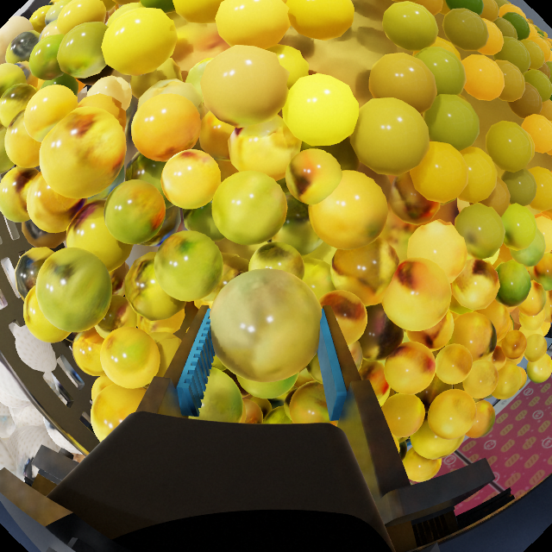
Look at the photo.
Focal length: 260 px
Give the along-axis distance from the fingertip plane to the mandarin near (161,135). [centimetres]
4.6 centimetres
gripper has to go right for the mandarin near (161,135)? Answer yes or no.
No
